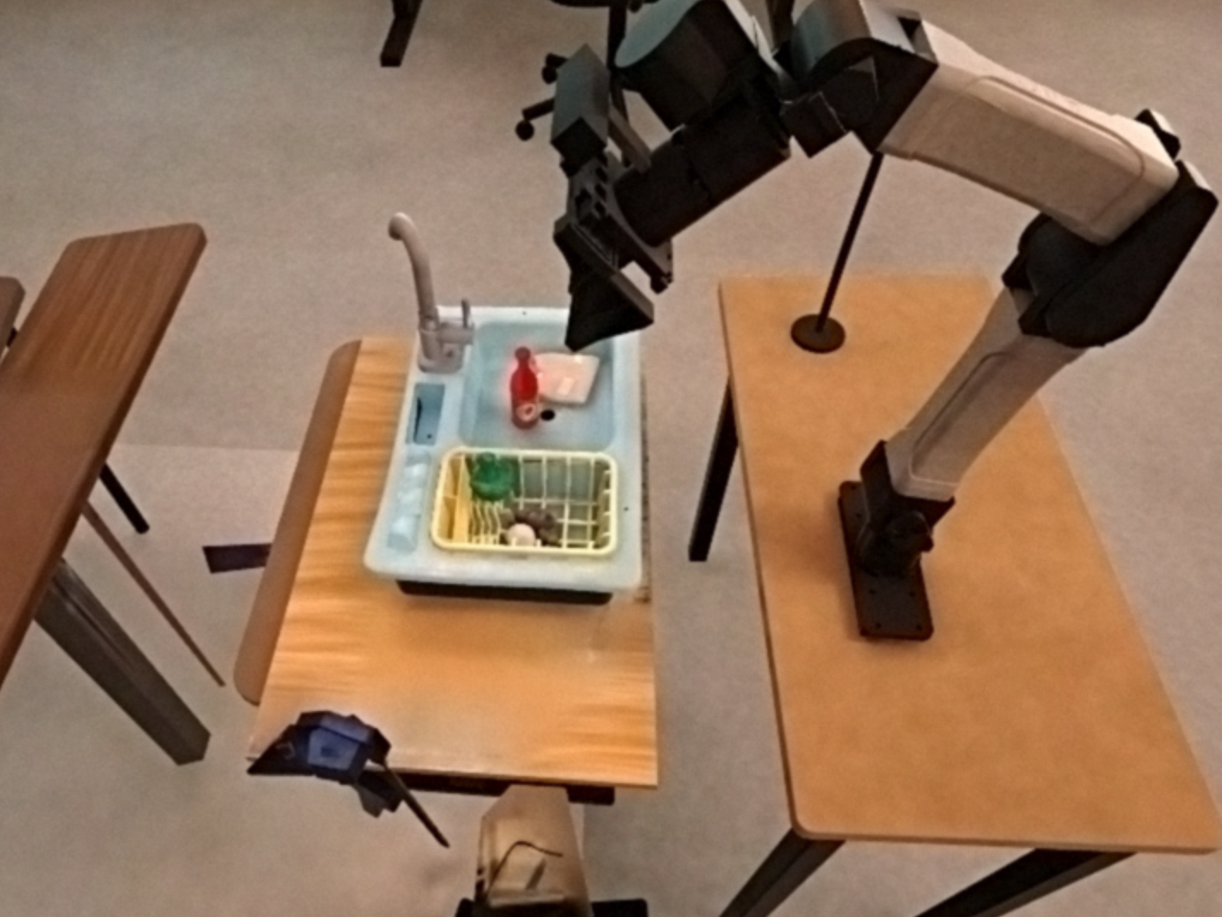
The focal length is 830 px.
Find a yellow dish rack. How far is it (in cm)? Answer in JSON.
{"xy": [450, 534], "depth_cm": 87.0}
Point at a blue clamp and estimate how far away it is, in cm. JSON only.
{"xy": [326, 732], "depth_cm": 72.9}
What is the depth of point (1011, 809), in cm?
76.3
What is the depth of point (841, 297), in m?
1.175
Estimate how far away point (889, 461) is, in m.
0.784
